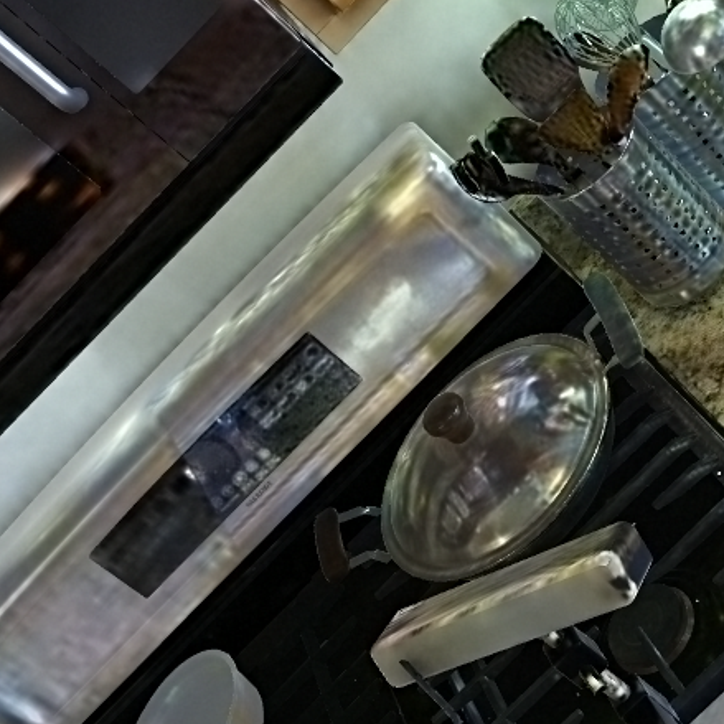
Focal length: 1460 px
The 3D distance between point (480, 172) and the domed cookware at (508, 446) comes to 0.26 meters.
The stove at (653, 385) lies at a distance from the silver ladle at (708, 32) of about 0.33 meters.
The silver ladle at (708, 32) is at a depth of 1.29 meters.
In terms of distance to the camera, between the stove at (653, 385) and point (136, 137) the larger belongs to the stove at (653, 385).
Judging by eye, the domed cookware at (508, 446) is 1.31 meters from the camera.
The distance between the lens and the silver utensil holder at (698, 261) is 1.43 meters.
From the lens, point (157, 215) is about 1.11 meters away.
